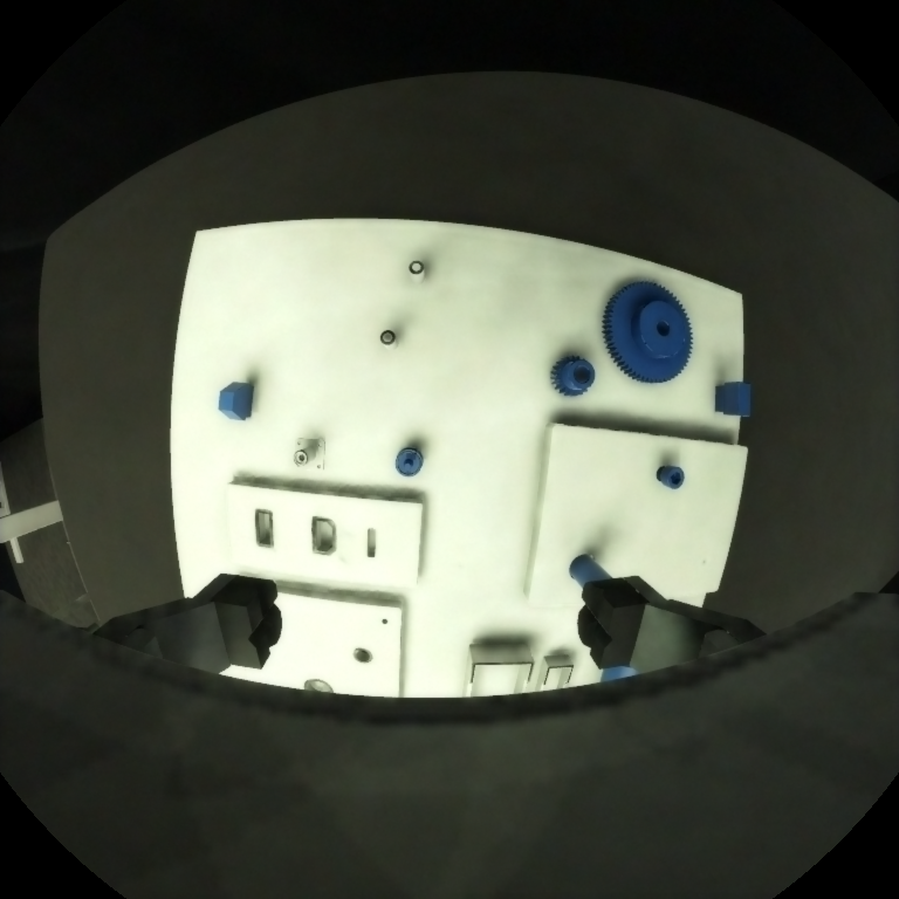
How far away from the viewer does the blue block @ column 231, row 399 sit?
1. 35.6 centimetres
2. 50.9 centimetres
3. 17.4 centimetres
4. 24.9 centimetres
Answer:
3.
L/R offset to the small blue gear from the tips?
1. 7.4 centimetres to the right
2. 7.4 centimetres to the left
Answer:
1.
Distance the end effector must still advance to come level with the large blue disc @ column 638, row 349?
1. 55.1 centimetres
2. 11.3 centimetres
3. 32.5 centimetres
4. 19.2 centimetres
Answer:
2.
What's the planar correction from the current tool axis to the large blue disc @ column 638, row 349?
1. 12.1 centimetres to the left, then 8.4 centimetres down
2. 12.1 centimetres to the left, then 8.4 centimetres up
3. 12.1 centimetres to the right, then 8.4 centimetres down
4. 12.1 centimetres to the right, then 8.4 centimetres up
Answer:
4.
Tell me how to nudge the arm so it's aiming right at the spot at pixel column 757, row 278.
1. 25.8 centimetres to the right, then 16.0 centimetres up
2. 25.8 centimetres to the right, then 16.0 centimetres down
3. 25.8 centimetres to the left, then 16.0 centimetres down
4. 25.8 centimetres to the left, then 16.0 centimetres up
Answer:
1.
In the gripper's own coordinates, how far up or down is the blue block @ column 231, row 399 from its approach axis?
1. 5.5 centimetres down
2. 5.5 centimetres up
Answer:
2.
